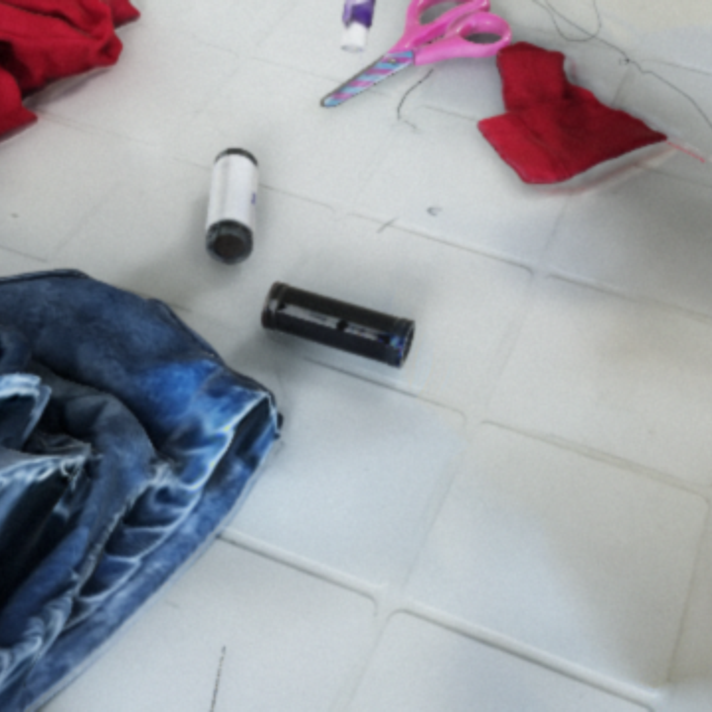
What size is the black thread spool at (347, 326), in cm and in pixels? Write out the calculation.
Physical size: about 5.9 cm
Endpoints: (265, 302), (411, 346)
Size in pixels = sqrt((411 - 265)^2 + (346 - 302)^2) = 152 px
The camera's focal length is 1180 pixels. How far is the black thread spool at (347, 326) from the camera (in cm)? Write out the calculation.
Distance from the camera = focal length * physical size / size in pixels = 1180 * 5.9 / 152 = 45.8 cm
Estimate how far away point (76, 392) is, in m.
0.391
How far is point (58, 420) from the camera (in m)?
0.388
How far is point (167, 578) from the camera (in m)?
0.378
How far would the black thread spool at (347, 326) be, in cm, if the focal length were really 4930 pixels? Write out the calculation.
Distance from the camera = focal length * physical size / size in pixels = 4930 * 5.9 / 152 = 191.4 cm
